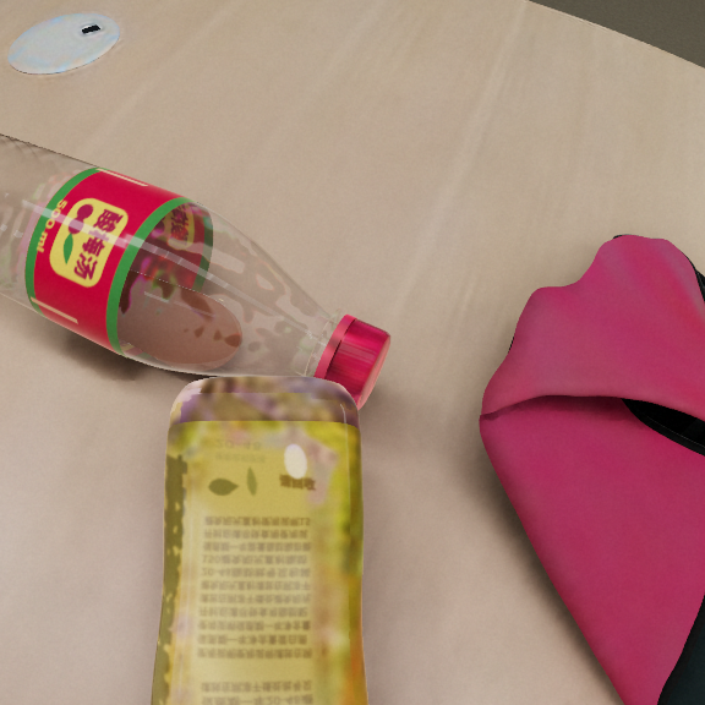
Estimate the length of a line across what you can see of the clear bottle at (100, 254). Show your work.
Actual size ≈ 6.0 cm
Opposite edges: (64, 327), (138, 180)
Apparent size = √((138 − 64)² + (327 − 180)²) = 165 px
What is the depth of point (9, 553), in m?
0.231
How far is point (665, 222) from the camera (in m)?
0.317
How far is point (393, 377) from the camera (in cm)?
26.9
